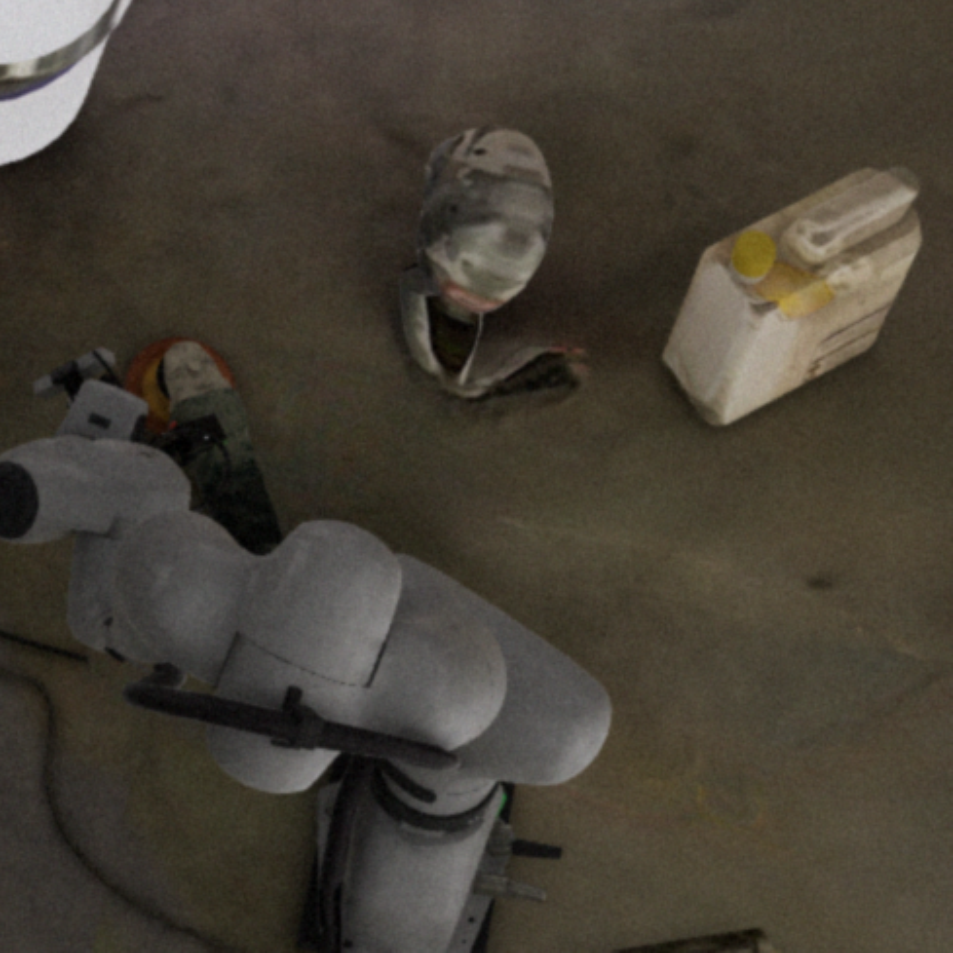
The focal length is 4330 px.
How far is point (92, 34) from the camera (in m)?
4.193
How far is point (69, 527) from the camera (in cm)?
377.7
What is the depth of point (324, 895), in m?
3.905
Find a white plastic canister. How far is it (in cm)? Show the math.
Position in the image: (805, 312)
Endpoints: (664, 364), (919, 228)
Size in the image = √((919 − 664)² + (364 − 228)²) = 289 px
True size ≈ 29.8 cm
Distance = focal length × true size / size in the image = 4330 × 29.8 / 289 = 446.5 cm
